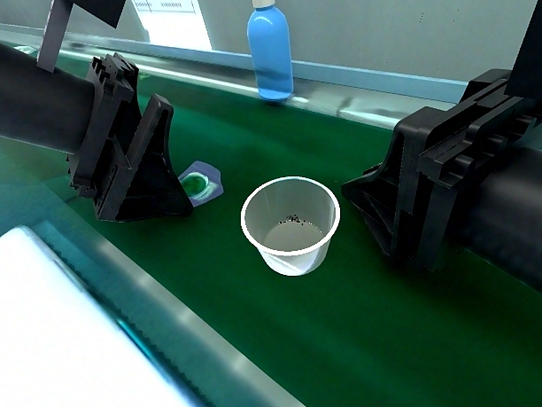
> What's the distance from my viewpoint to the blue bottle at pixel (270, 43)? Report lengths in cm. Round it. Answer in a sentence.
The estimated depth of the blue bottle at pixel (270, 43) from the camera is 31 cm.
> What's the distance from my viewpoint to the round container at pixel (264, 210)? Report lengths in cm. Round it. Answer in a sentence.
The estimated depth of the round container at pixel (264, 210) from the camera is 22 cm.
> What's the distance from my viewpoint to the spot at (51, 290)? Report lengths in cm. Round it. Answer in a sentence.
The estimated depth of the spot at (51, 290) from the camera is 20 cm.
> What's the distance from my viewpoint to the spot at (161, 182)? Report lengths in cm. Round it. Answer in a sentence.
The estimated depth of the spot at (161, 182) from the camera is 22 cm.
> What's the distance from my viewpoint to the spot at (71, 108)? Report lengths in cm. Round it. Answer in a sentence.
The estimated depth of the spot at (71, 108) from the camera is 17 cm.
> What's the distance from my viewpoint to the spot at (436, 10)? Report lengths in cm. Round it. Answer in a sentence.
The estimated depth of the spot at (436, 10) from the camera is 26 cm.
> How far back from the lens is the spot at (499, 337)? Report lengths in cm. Round it. Answer in a sentence.
The camera is separated from the spot at (499, 337) by 16 cm.
> Could you estimate how far the spot at (34, 215) is from the camera? Report lengths in cm. Round it. Answer in a sentence.
In camera coordinates, the spot at (34, 215) has a depth of 30 cm.
